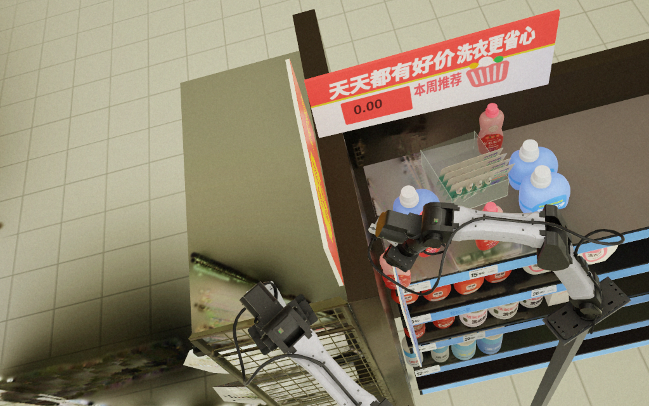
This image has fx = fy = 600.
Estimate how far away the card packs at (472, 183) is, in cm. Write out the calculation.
Real span ≈ 18.0 cm
Endpoints: (448, 192), (509, 171)
Span in pixels = √((509 - 448)² + (192 - 171)²) = 65 px
Depth = focal length × real span / span in pixels = 600 × 18.0 / 65 = 166.2 cm
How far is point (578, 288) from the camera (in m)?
1.366
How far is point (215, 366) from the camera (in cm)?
185.3
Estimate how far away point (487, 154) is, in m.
1.633
